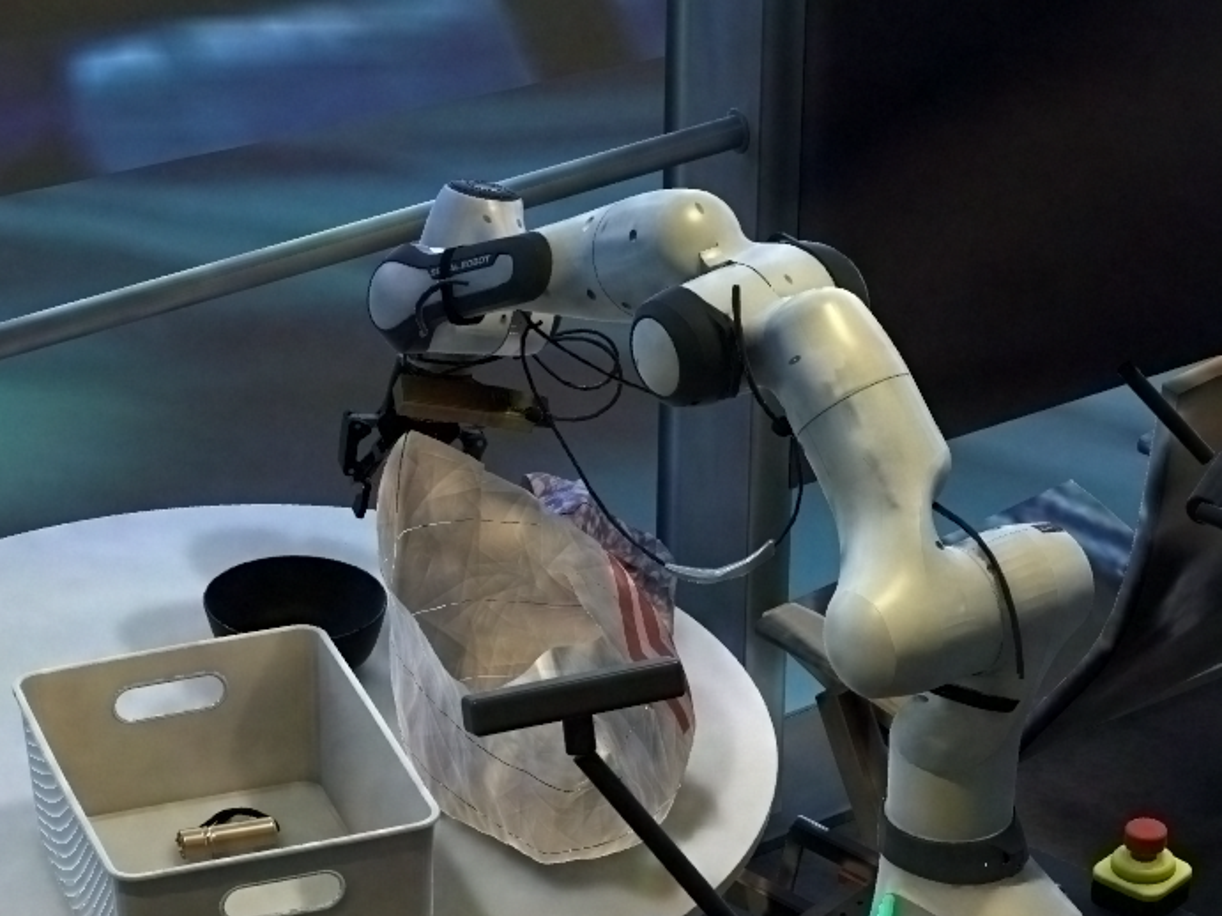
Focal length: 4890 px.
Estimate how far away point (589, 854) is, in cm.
437.9
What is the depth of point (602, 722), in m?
4.30
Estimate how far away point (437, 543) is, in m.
4.52
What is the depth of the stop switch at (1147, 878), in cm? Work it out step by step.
Physical span ≈ 7.8 cm
Edges: (1113, 852), (1181, 905)
Span in the image = sqrt((1181 - 1113)^2 + (905 - 852)^2) = 86 px
Distance = focal length * physical span / span in the image = 4890 * 7.8 / 86 = 443.5 cm
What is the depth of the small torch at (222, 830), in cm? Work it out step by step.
Physical span ≈ 9.3 cm
Edges: (175, 840), (275, 821)
Span in the image = sqrt((275 - 175)^2 + (840 - 821)^2) = 102 px
Distance = focal length * physical span / span in the image = 4890 * 9.3 / 102 = 445.9 cm
